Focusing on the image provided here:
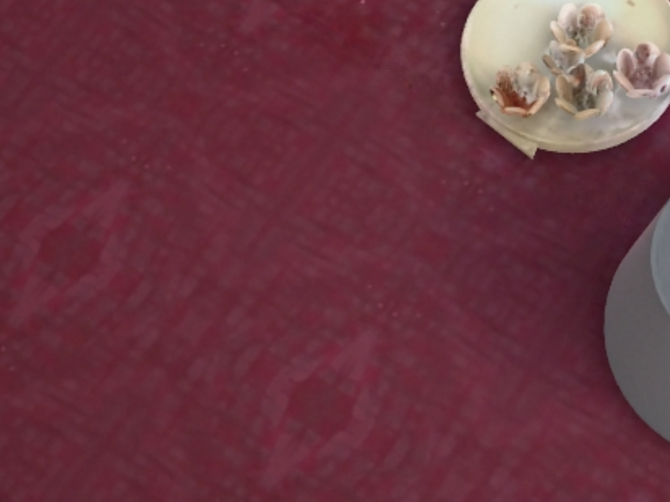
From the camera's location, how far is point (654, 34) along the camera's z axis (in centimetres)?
81.9

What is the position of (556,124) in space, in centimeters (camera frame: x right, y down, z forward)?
(9.3, -5.3, 80.6)

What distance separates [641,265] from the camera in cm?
73.8

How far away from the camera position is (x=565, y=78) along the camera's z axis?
801 mm

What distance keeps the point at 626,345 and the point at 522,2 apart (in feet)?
0.566

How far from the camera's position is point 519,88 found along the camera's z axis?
0.805 meters

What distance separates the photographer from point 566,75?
803 mm

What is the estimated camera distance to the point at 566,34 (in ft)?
2.680

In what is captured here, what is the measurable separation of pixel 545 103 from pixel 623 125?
35 mm

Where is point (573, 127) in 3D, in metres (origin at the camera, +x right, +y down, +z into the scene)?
(0.099, -0.052, 0.804)

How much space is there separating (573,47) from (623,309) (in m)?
0.123

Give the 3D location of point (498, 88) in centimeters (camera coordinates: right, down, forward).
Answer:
(6.8, -6.8, 80.5)

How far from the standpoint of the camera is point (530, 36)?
0.826m

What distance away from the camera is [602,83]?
799 mm

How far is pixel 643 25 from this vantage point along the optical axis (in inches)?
32.37
